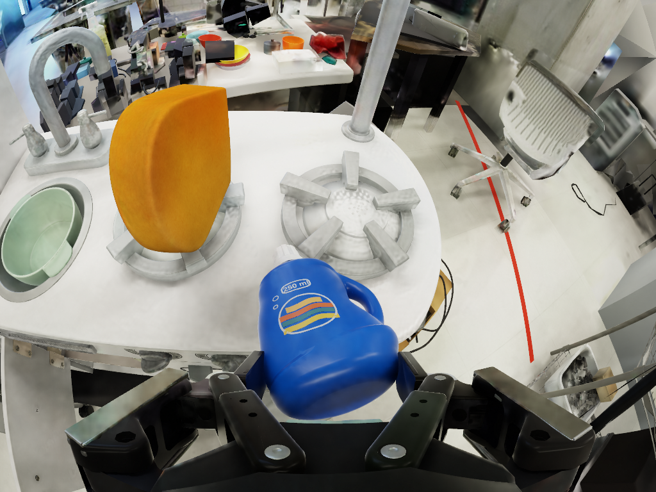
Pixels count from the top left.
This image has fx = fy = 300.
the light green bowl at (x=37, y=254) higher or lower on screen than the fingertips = Higher
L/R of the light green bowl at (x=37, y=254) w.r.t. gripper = Left
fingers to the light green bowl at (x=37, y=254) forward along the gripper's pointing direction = 94 millimetres
